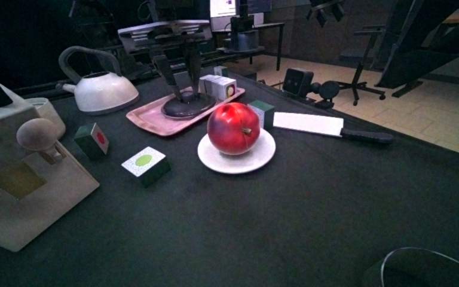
What's the distance from my viewpoint to the red toy apple, in cm? Answer in a sentence.
Its depth is about 16.7 centimeters.

how wide would u say the small green block at (94, 149) is
[cm] Tell me briefly.
Probably around 3.9 centimeters.

Can you estimate how wide the white kettle actually is, in cm? Answer in a sentence.
I'd estimate 10.9 centimeters.

